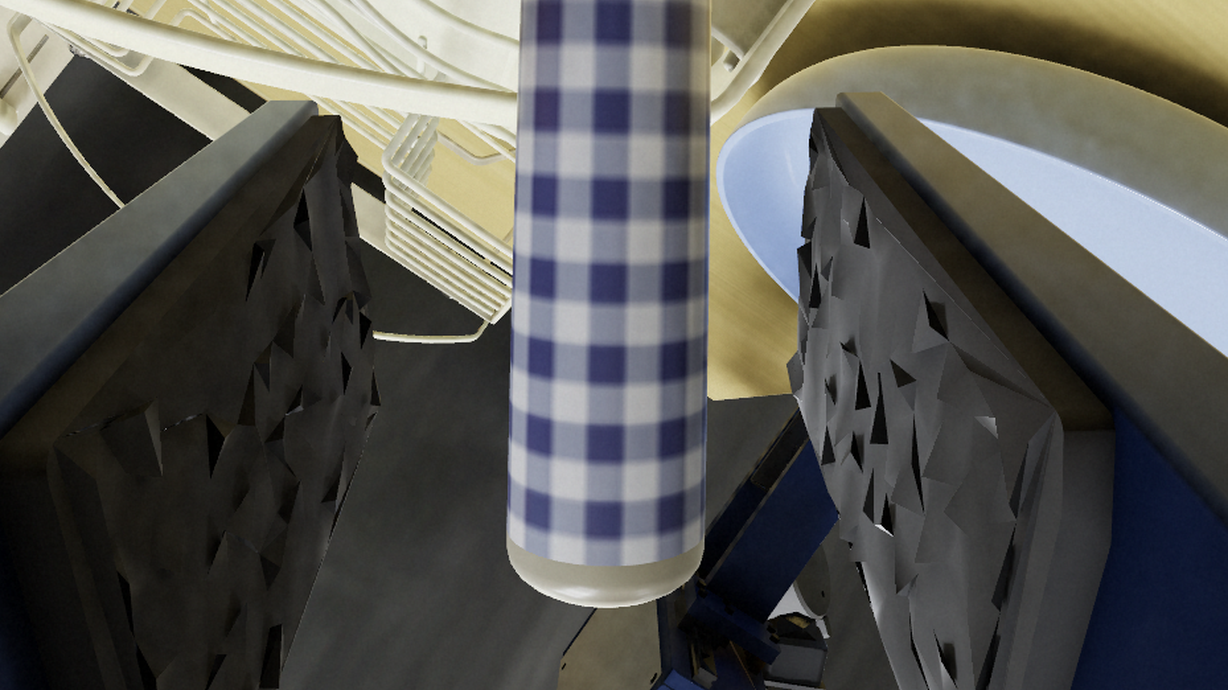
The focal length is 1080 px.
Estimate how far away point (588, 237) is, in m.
0.072
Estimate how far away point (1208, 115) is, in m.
0.231
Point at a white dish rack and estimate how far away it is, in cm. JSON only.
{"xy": [175, 87], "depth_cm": 49.0}
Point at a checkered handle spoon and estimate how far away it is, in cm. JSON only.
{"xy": [575, 194], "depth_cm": 7.2}
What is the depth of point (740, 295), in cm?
56.1
